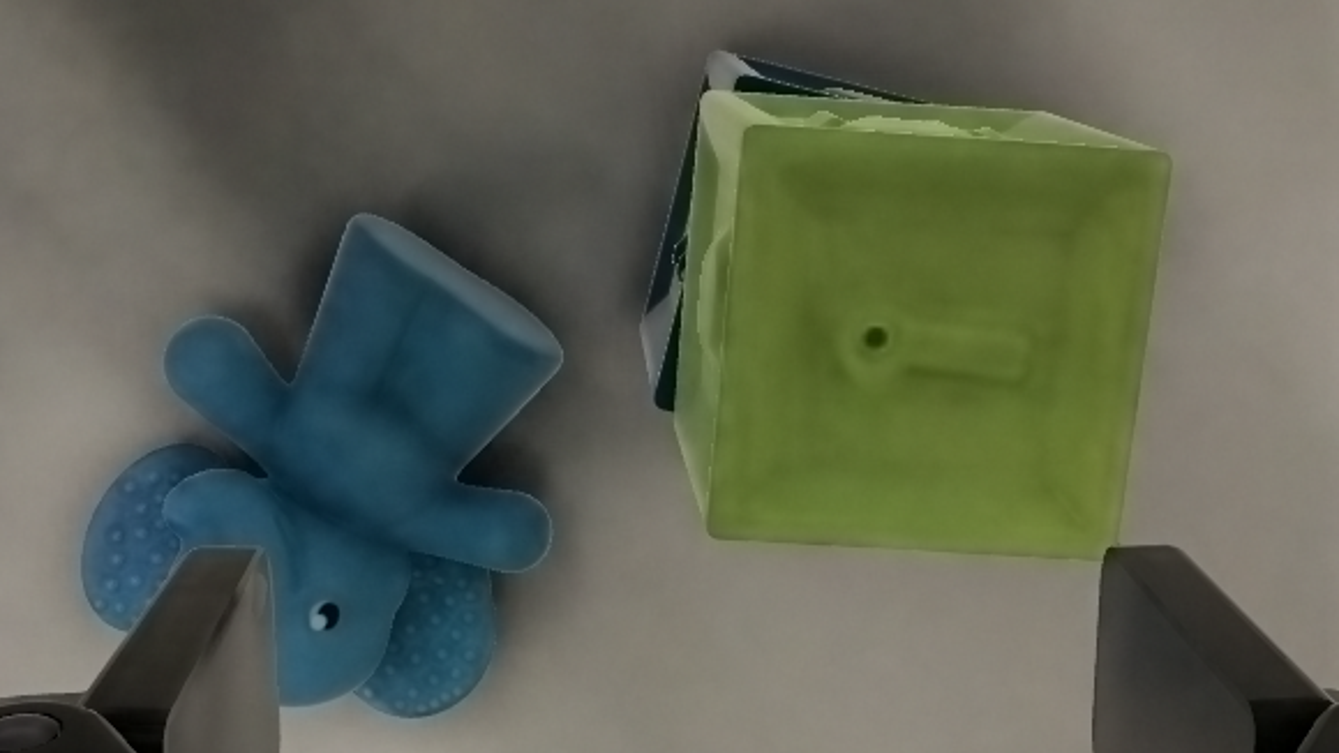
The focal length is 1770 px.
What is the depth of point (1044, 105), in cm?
32.4
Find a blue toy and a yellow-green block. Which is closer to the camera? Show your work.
Blue toy: at (453, 343), depth: about 30.2 cm
Yellow-green block: at (885, 354), depth: about 22.3 cm
Depths: 22.3 < 30.2
Closer: yellow-green block
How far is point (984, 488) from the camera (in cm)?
22.8
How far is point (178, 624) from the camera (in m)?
0.13
